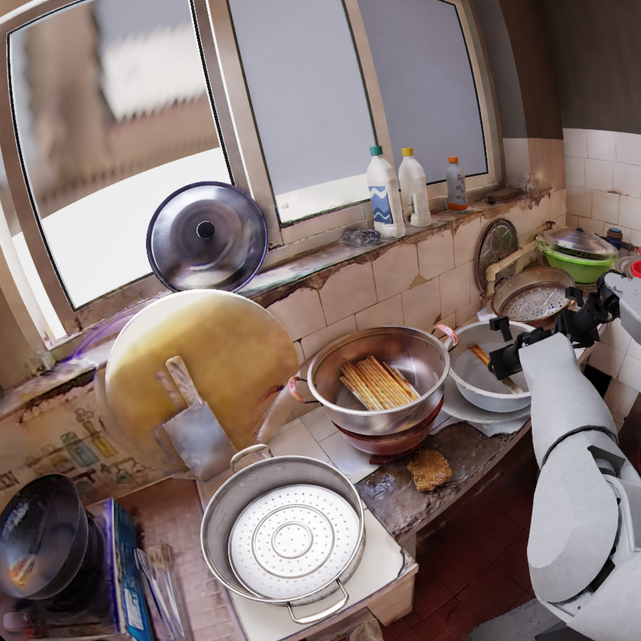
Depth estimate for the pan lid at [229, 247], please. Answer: Around 629 millimeters.
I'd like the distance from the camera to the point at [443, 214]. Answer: I'd say 908 millimeters.
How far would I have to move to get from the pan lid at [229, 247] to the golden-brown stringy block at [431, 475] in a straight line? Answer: They're about 613 millimeters apart.
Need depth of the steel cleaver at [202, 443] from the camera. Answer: The camera is 636 millimeters from the steel cleaver at [202, 443].
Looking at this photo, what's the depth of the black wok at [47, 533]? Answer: Depth: 376 millimeters.
